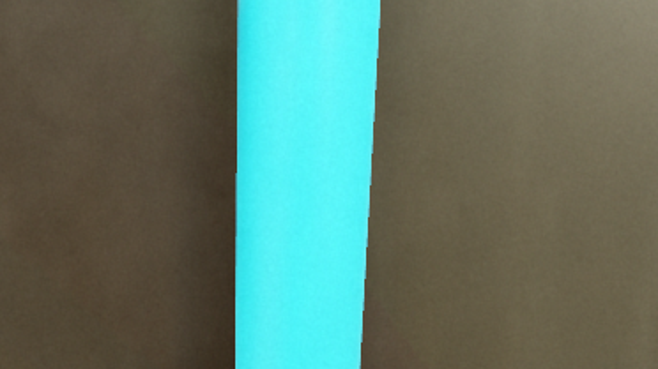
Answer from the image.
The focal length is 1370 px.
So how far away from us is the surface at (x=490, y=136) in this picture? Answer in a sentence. The camera sees the surface at (x=490, y=136) at a depth of 13 cm.
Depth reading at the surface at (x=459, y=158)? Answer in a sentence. The surface at (x=459, y=158) appears at a camera distance of 13 cm.
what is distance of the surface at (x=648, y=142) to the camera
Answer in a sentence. The range from the camera to the surface at (x=648, y=142) is 13 cm.
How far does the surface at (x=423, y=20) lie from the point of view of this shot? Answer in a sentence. From the viewpoint of this photo, the surface at (x=423, y=20) is 12 cm away.
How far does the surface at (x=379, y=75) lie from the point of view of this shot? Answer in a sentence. From the viewpoint of this photo, the surface at (x=379, y=75) is 13 cm away.
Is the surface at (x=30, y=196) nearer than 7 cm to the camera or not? no
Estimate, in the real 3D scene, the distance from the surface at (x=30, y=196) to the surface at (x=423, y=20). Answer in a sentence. The 3D distance between the surface at (x=30, y=196) and the surface at (x=423, y=20) comes to 4 cm.
